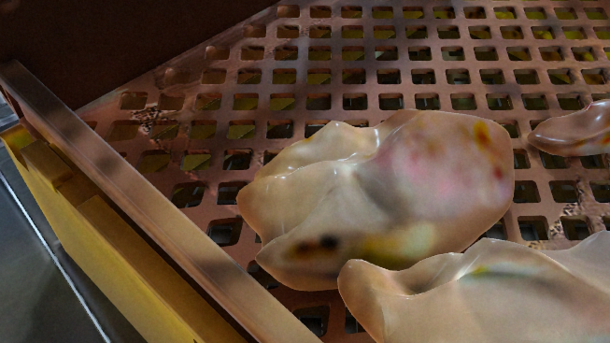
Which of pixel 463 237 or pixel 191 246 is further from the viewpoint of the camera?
pixel 463 237

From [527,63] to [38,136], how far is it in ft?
1.17

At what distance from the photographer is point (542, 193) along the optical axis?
36.4 centimetres

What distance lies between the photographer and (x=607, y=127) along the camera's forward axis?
38.4cm

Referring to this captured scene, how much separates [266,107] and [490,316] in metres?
0.22

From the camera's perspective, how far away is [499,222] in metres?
0.50

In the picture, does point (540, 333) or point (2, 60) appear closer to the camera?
point (540, 333)

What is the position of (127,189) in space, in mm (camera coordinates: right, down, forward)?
(-88, 9, 289)

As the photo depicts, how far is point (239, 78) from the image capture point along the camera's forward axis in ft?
1.66

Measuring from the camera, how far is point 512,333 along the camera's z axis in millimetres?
246

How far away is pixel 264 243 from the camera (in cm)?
28.7

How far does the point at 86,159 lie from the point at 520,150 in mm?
275

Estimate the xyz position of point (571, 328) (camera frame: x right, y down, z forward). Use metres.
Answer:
(0.118, 0.070, 0.255)

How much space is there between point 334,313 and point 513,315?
9.6 cm

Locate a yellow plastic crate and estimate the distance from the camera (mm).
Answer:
(148,301), 306 mm

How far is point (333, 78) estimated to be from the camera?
436 millimetres

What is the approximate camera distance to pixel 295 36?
0.53 metres

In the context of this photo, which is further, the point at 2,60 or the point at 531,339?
the point at 2,60
